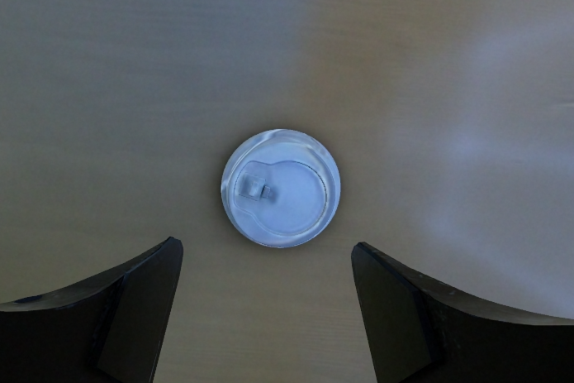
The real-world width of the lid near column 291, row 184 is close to 8 centimetres.
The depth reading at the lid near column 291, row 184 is 19 centimetres.
